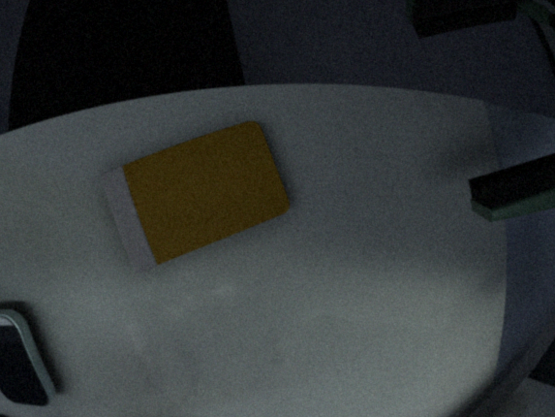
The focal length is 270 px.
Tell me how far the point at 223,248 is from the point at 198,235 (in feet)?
0.042

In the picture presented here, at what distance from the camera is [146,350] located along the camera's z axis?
93 mm

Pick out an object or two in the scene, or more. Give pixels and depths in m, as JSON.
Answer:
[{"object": "flat yellow-orange block", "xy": [202, 194], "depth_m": 0.097}]

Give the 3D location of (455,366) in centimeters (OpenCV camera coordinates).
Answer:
(13.0, 11.7, 14.5)

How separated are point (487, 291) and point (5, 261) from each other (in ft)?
0.963

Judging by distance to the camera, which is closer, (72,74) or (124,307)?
(124,307)

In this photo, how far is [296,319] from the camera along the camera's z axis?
112 millimetres

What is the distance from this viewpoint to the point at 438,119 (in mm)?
141

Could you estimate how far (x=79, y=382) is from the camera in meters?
0.082

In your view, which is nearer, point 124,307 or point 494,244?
point 124,307

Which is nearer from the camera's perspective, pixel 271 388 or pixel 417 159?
pixel 271 388

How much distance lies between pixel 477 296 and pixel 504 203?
0.129m

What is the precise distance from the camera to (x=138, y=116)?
0.313ft

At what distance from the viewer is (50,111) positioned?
38.0 cm

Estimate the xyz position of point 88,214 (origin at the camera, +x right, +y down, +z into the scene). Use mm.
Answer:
(-75, 3, 89)

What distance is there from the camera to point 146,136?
96mm

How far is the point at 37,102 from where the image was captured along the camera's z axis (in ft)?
1.208

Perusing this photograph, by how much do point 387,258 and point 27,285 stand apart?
0.171m
